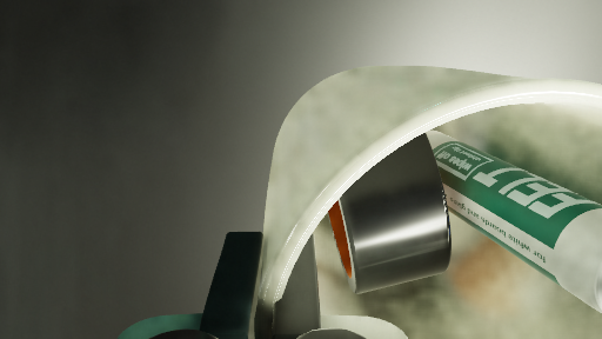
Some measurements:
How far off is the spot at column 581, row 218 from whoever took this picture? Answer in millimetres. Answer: 117 mm
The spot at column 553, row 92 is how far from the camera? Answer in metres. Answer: 0.087 m
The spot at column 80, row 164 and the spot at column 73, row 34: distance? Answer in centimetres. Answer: 7.0 cm
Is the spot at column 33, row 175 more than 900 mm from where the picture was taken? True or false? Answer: false
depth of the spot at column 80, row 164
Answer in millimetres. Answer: 350 mm
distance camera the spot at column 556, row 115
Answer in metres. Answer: 0.119 m
